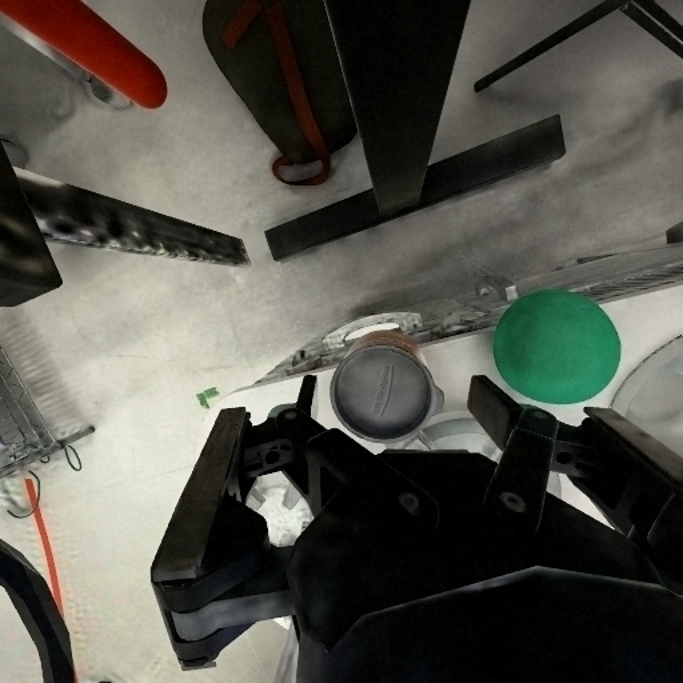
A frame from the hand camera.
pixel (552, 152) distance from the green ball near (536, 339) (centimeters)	56.4
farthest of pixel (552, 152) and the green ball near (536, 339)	pixel (552, 152)
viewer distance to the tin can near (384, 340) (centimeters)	17.7
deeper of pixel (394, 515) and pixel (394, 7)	pixel (394, 7)
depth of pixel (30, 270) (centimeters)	6.4
